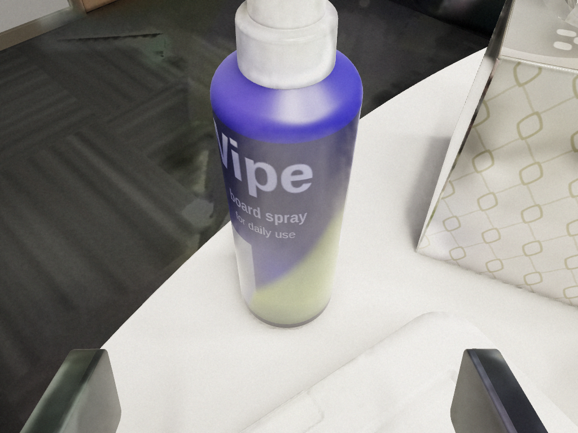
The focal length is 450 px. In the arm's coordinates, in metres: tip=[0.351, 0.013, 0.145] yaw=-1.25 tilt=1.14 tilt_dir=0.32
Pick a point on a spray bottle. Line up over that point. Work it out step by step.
Spray bottle: pixel (269, 152)
Spot straight below the gripper: (286, 425)
Offset right in the image ≈ -0.005 m
Offset up in the image ≈ 0.060 m
Image right, in the arm's axes = (cos(yaw), sin(yaw)) = (cos(-1.25), sin(-1.25)) = (0.315, -0.949)
Image up, in the arm's axes = (-sin(yaw), cos(yaw)) = (0.949, 0.315)
Move = offset right × image right + offset up × image up = -0.005 × (0.315, -0.949) + 0.060 × (0.949, 0.315) = (0.055, 0.024) m
Target = tip + move = (0.351, 0.013) + (0.055, 0.024) = (0.406, 0.037) m
Length of the move = √(0.055² + 0.024²) = 0.060 m
Lined up before the move (within 0.02 m)? 0.060 ≥ 0.02, so no
